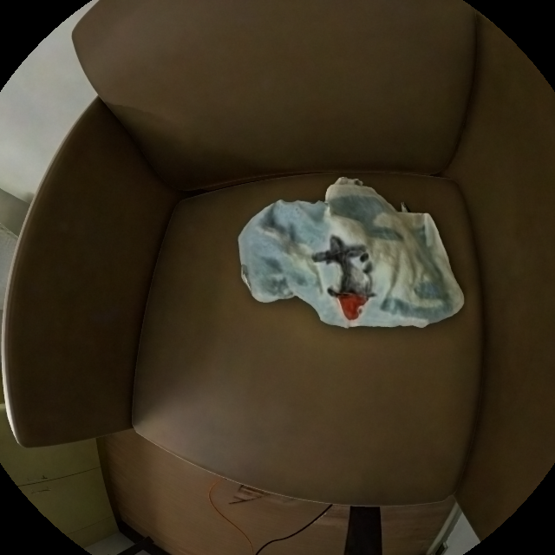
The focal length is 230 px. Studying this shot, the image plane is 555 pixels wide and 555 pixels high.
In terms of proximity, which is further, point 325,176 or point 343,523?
point 343,523

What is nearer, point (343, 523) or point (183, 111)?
point (183, 111)

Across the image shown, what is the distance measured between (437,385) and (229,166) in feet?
1.474

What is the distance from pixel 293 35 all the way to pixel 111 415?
624mm

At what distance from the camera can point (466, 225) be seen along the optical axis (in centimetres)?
25.1

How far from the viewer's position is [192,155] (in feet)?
1.141

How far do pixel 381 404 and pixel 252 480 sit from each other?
0.204m

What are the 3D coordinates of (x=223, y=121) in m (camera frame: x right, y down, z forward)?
(-0.082, -0.236, 0.287)

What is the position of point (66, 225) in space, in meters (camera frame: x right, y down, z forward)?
(-0.305, -0.076, 0.227)

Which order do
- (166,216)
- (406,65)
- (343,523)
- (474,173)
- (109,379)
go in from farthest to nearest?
(343,523)
(166,216)
(109,379)
(474,173)
(406,65)

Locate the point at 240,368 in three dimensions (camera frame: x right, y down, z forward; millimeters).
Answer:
(-47, 117, 277)

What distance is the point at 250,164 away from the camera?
358mm

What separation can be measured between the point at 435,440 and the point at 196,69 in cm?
55.9

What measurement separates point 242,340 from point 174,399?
0.154m

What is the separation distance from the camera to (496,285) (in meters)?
0.190

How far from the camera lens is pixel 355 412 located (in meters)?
0.220

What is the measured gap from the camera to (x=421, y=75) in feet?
0.538

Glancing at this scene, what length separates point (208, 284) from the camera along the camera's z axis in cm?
33.6

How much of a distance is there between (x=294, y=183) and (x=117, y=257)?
0.330 m

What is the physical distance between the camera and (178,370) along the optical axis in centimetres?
30.7

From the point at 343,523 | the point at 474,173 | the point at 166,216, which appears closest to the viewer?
the point at 474,173

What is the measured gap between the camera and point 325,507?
52.0cm

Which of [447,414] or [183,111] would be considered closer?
[447,414]
